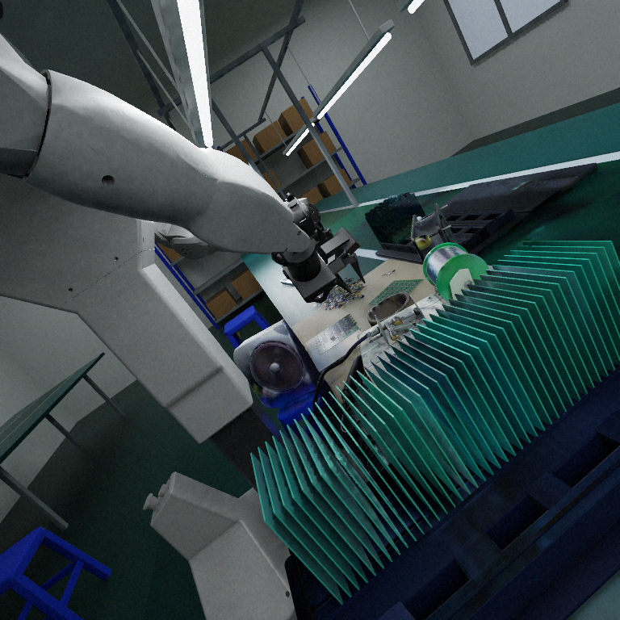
Q1. Let me know the depth of the boards at x=571, y=322. Give it in cm.
A1. 34.5cm.

Q2. How far back from the spot at pixel x=128, y=123 is the spot at pixel x=74, y=215 along the optical axis? Give it in cm.
A2. 38.4cm.

Q3. From this vantage point, how far off is the spot at pixel x=180, y=240? Give it in cm.
A3. 110.5cm.

Q4. the depth at the spot at pixel x=496, y=299? Give it in cm.
A4. 37.2cm.

Q5. Compute the depth of the spot at pixel x=563, y=444 in camera coordinates. Give it in cm.
A5. 33.6cm.

Q6. Is the distance from the camera to the spot at pixel x=137, y=597 greater than the distance to the spot at pixel x=287, y=343?
A6. Yep.

